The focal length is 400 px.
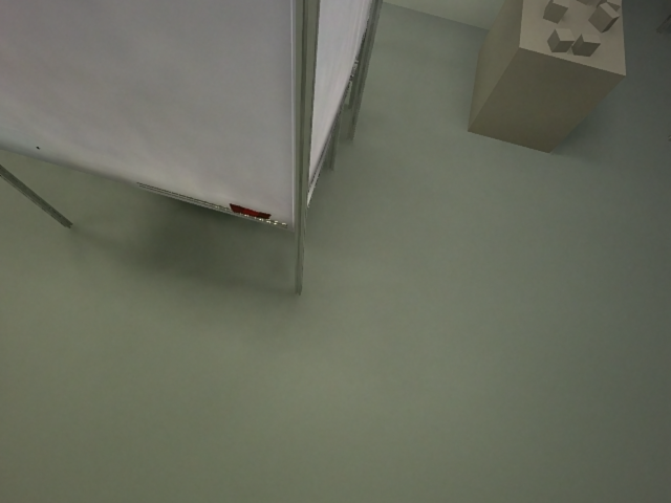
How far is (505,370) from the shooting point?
2.00 meters

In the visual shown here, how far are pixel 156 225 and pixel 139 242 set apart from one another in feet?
0.40

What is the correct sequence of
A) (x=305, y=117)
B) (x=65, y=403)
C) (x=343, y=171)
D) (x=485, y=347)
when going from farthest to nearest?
(x=343, y=171) > (x=485, y=347) > (x=65, y=403) > (x=305, y=117)

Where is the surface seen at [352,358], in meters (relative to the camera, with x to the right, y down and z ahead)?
(0.085, 0.528, 1.947)

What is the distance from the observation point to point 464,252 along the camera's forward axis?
2.23 meters

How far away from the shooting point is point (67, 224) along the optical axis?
2.03m

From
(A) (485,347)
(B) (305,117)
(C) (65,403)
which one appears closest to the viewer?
(B) (305,117)

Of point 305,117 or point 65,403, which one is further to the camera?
point 65,403

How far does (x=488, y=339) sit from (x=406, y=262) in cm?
57.5

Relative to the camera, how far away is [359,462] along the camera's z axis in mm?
1778

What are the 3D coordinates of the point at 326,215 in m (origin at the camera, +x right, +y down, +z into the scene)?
(-0.050, -0.204, 2.232)

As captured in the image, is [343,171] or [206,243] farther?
[343,171]

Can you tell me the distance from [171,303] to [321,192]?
1.00 meters

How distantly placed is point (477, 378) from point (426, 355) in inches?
10.83

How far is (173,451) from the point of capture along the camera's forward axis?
1.72 metres

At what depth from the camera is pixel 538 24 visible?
2.05 m

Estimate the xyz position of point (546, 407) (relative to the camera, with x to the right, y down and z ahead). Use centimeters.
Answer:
(104.1, 76.7, 195.2)

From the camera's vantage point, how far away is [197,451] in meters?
1.73

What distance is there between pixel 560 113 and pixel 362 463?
84.80 inches

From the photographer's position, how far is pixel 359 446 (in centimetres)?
180.2

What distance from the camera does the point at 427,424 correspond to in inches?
73.47

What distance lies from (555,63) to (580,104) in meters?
0.33

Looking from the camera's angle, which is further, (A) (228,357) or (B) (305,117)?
(A) (228,357)
